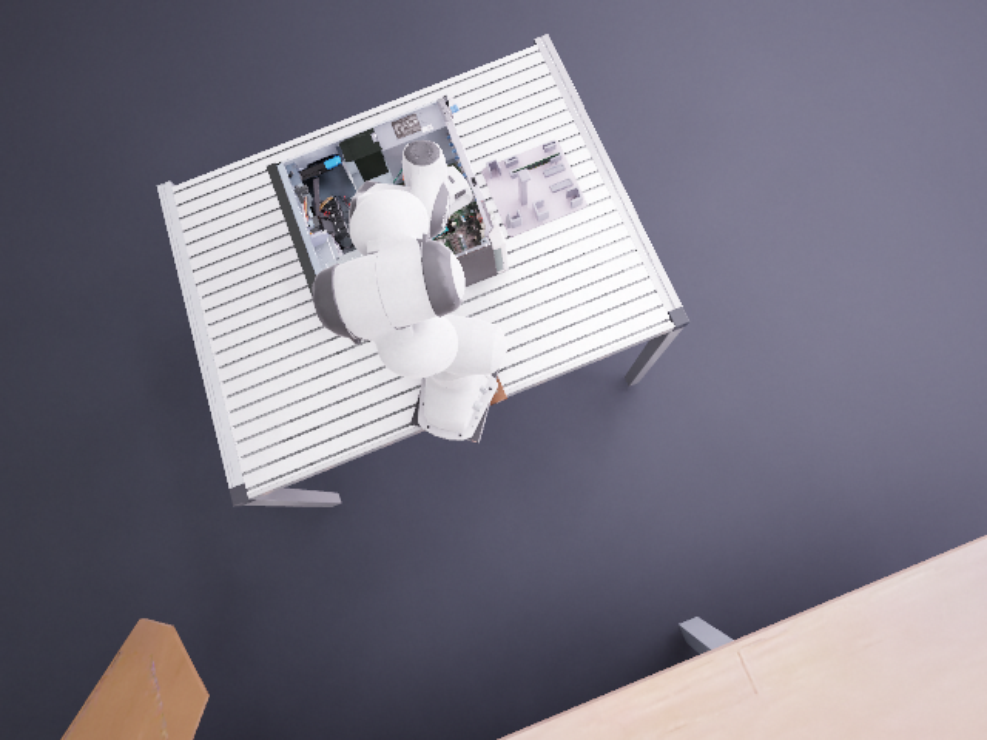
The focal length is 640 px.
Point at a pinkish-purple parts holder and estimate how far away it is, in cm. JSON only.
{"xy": [517, 193], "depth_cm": 169.9}
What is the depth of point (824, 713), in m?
1.666
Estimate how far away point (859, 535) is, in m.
2.211
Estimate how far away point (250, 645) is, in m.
2.255
